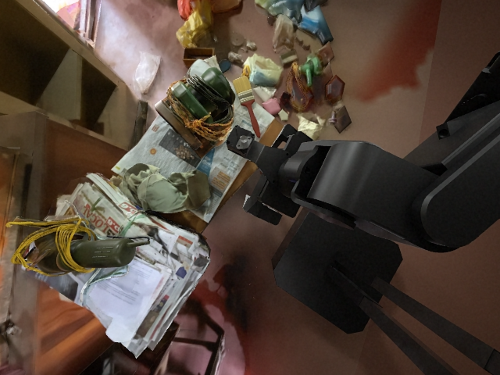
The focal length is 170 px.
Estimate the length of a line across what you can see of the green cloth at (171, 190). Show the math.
Actual size ≈ 33.3 cm
Edge pixels: (112, 184), (210, 194)
Size in pixels = √((210 - 112)² + (194 - 184)²) = 99 px
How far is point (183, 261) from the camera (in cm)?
51.6
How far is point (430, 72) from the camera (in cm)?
134.3
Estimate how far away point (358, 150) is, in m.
0.138
